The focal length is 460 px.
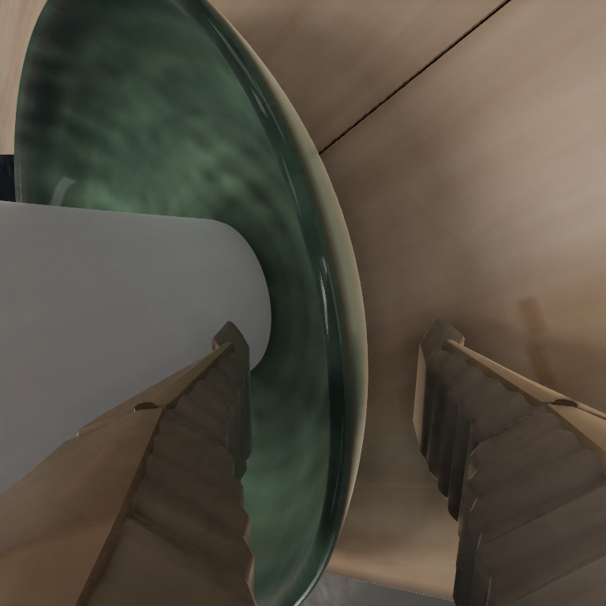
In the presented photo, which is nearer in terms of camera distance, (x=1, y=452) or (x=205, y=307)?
(x=1, y=452)

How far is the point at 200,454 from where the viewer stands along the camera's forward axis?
0.214 feet

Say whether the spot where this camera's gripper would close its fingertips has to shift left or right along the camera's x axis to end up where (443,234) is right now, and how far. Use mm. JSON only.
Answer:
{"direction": "right", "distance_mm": 30}

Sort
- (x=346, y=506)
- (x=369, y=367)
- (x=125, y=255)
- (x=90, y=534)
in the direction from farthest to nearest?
1. (x=369, y=367)
2. (x=125, y=255)
3. (x=346, y=506)
4. (x=90, y=534)

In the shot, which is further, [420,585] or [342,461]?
[420,585]

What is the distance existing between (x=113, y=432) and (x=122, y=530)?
0.024 metres

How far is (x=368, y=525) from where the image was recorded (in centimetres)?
16.4

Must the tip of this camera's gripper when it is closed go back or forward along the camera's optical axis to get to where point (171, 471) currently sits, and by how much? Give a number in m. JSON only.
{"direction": "back", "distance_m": 0.061}

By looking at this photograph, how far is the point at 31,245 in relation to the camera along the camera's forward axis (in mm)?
109

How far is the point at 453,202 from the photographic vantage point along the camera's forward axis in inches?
4.63

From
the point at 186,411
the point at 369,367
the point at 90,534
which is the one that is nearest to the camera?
the point at 90,534

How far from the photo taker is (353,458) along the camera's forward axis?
0.295 ft

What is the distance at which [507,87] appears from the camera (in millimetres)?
103

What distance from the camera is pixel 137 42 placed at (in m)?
0.144

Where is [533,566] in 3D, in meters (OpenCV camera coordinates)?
(0.023, 0.026, 0.046)

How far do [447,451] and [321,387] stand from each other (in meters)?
0.059

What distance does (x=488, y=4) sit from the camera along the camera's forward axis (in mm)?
103

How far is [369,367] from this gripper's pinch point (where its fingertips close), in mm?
36

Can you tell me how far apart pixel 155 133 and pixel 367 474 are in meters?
0.150

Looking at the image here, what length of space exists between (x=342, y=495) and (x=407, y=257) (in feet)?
0.224

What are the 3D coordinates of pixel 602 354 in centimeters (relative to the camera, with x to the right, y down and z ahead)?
(6.5, 1.1, 10.0)

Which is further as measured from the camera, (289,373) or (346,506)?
(289,373)

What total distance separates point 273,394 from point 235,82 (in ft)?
0.347

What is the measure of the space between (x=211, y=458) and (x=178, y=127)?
5.49 inches

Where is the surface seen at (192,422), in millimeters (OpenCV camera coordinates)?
(-18, 19, 73)

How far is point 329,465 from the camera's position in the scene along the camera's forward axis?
89mm

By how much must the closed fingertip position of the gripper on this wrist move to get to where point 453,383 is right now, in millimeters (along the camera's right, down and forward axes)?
(21, -4, -27)
